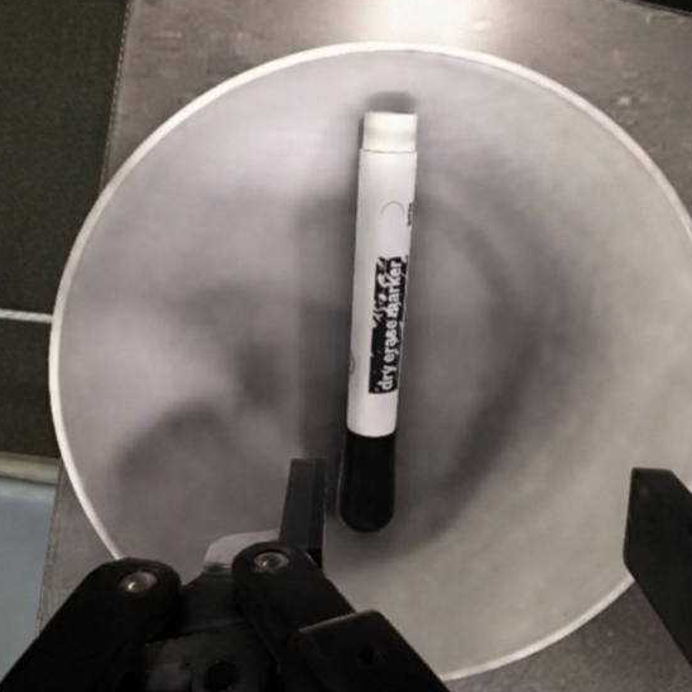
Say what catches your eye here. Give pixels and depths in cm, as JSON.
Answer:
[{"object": "marker", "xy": [375, 394], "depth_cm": 24.0}]

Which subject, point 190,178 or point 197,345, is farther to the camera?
point 197,345

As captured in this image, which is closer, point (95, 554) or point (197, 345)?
point (197, 345)

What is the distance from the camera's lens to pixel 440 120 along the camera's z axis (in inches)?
8.94

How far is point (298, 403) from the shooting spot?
266 mm

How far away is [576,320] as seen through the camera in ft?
0.82

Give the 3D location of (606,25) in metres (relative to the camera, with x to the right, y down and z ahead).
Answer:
(0.080, -0.099, 0.243)

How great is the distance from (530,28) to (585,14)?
0.02 m

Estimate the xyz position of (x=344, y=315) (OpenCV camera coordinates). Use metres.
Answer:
(-0.001, -0.010, 0.258)

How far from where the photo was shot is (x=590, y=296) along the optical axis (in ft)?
0.80

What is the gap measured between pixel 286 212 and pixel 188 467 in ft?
0.28

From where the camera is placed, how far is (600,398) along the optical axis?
0.815 feet

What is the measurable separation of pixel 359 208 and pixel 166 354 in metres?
0.08

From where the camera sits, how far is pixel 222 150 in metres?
0.22

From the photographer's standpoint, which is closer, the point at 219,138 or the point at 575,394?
the point at 219,138

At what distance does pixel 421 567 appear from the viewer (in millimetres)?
259

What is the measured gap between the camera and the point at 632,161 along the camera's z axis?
0.19 m

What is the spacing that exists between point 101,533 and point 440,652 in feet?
0.33
